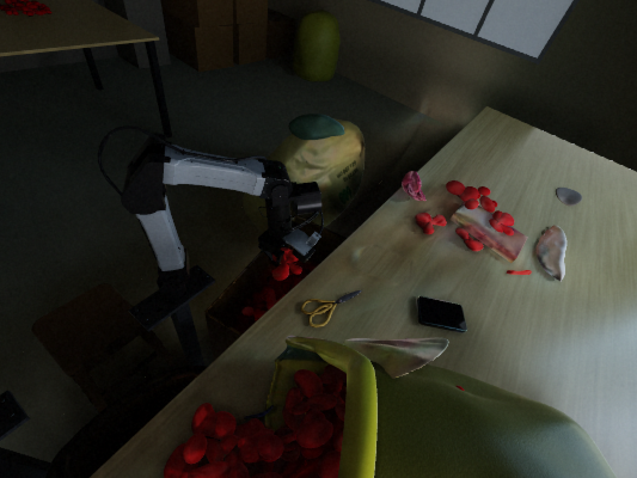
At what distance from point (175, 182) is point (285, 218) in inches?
9.54

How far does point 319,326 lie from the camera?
0.875 metres

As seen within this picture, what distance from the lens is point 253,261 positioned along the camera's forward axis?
4.378 ft

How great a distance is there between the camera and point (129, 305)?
1.167m

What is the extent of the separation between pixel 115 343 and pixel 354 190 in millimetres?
1455

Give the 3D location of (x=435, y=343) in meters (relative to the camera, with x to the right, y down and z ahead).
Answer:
(0.256, 0.226, 0.659)

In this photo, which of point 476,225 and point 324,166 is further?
point 324,166

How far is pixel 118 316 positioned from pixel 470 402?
3.789 ft

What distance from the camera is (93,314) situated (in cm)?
112.1

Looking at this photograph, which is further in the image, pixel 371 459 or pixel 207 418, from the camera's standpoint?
pixel 207 418

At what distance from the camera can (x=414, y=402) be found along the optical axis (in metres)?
0.531

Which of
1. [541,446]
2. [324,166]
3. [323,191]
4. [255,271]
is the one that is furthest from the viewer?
[323,191]

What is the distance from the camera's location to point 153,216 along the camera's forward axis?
2.009 feet

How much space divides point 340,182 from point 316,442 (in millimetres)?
1481

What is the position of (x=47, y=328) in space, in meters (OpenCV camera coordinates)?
(-0.915, 0.298, 1.066)

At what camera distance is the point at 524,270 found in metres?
1.176

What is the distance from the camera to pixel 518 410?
60.2cm
